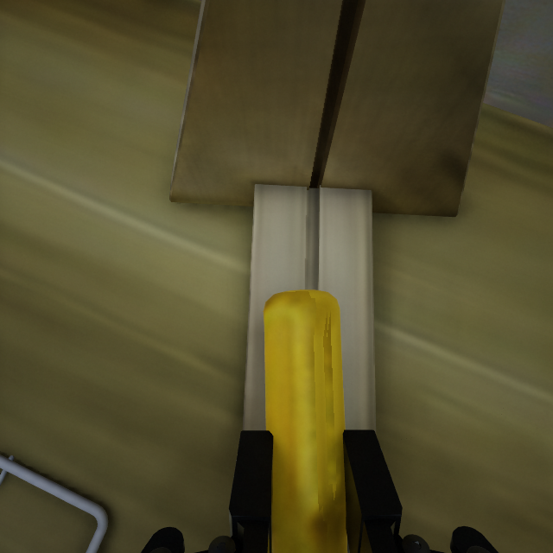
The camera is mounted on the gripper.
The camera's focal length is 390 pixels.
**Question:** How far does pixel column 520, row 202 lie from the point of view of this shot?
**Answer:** About 18.8 centimeters

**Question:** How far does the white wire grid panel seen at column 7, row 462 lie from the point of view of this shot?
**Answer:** About 15.9 centimeters

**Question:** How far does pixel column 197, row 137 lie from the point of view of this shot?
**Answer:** About 13.1 centimeters

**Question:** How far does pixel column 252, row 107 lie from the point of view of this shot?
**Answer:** About 11.4 centimeters

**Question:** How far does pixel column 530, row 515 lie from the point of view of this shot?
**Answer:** About 16.0 centimeters

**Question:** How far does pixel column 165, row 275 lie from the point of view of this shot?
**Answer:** About 18.0 centimeters

